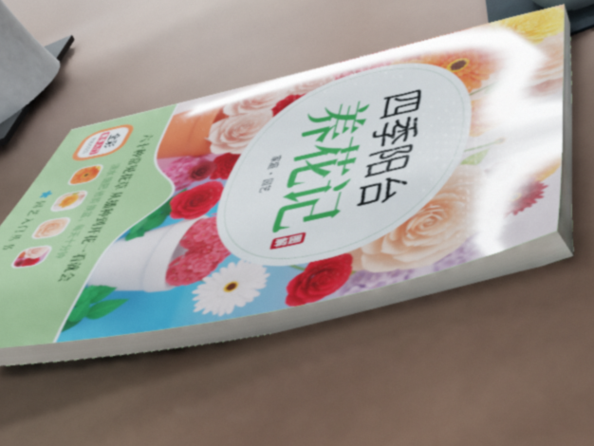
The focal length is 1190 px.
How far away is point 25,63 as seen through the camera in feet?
2.472

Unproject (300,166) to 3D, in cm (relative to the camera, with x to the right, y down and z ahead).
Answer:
(0.1, -2.2, 46.5)

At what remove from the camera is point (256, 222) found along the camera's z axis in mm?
441

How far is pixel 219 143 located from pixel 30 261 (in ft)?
0.305

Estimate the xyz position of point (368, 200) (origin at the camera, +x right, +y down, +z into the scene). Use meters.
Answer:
(0.026, -0.008, 0.423)

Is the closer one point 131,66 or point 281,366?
point 281,366

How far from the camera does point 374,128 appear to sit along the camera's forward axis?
0.467 meters

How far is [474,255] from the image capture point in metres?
0.365

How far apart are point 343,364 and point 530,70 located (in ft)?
0.507

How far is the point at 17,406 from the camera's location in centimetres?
43.7

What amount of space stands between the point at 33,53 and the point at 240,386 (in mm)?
443

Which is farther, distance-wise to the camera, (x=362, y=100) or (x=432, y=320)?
(x=362, y=100)

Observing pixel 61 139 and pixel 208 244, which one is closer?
pixel 208 244

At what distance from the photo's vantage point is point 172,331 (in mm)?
405

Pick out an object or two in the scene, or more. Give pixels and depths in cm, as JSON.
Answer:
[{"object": "book", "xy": [478, 152], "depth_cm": 41.9}]

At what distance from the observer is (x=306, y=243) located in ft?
1.365

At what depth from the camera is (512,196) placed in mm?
384

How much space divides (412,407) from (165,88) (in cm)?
38.8
